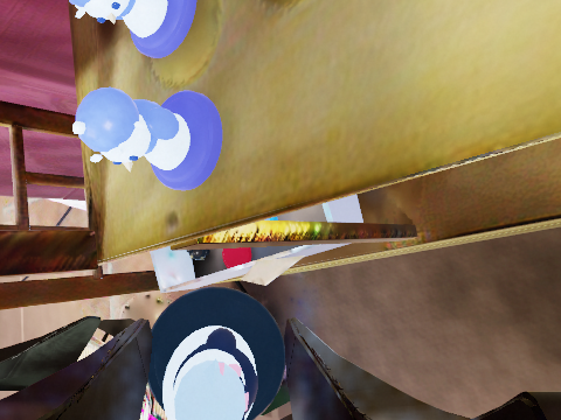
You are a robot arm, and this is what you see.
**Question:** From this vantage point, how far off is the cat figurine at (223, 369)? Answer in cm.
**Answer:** Approx. 11.2 cm.

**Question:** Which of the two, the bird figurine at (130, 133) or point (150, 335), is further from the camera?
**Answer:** The bird figurine at (130, 133).

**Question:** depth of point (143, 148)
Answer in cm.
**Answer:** Approx. 18.4 cm.

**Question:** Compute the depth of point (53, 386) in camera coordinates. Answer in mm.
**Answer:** Approx. 83 mm.

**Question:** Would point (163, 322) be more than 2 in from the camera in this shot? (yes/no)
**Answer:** Yes.

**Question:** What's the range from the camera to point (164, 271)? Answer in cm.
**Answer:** Approx. 59.1 cm.

